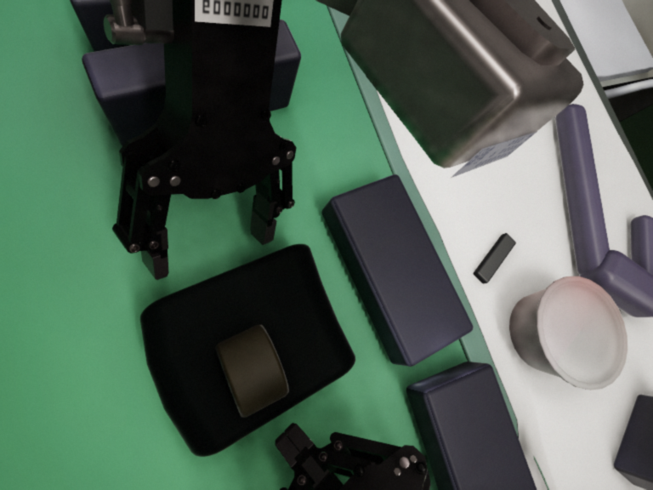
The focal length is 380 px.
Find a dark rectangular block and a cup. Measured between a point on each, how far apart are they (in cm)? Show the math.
Dark rectangular block: at (457, 431), depth ≈ 26.4 cm
Cup: at (578, 323), depth ≈ 30.0 cm
Offset across the image ≈ 12.8 cm
Depth offset = 30.0 - 26.4 = 3.6 cm
Total distance = sqrt(offset across the image^2 + depth offset^2) = sqrt(12.8^2 + 3.6^2) = 13.3 cm
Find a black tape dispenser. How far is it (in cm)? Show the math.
Pixel: (207, 372)
Edge pixels: (156, 389), (334, 314)
Apparent size = sqrt((334 - 156)^2 + (389 - 314)^2) = 193 px
Actual size ≈ 11.0 cm
Distance = focal length * actual size / apparent size = 380 * 11.0 / 193 = 21.7 cm
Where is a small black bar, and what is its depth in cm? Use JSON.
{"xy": [502, 252], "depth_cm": 33.5}
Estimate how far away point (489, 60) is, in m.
0.07
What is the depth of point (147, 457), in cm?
24.0
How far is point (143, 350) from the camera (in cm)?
25.4
